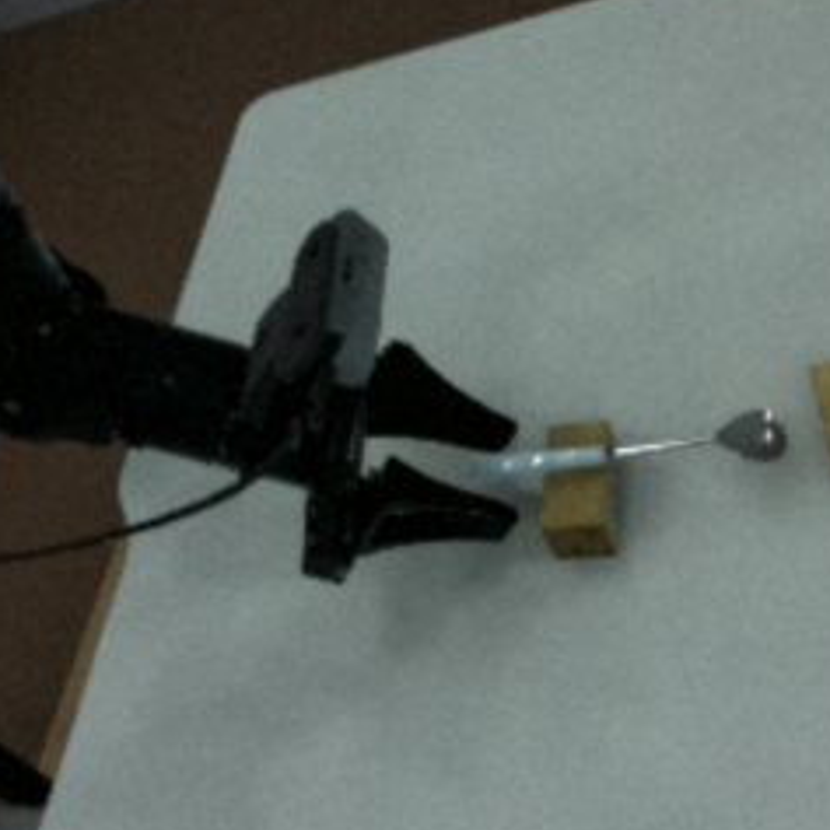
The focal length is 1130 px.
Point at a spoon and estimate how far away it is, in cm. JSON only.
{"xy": [747, 443], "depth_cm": 49.9}
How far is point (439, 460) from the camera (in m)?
0.601
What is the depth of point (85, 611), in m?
1.746
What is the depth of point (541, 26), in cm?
82.3
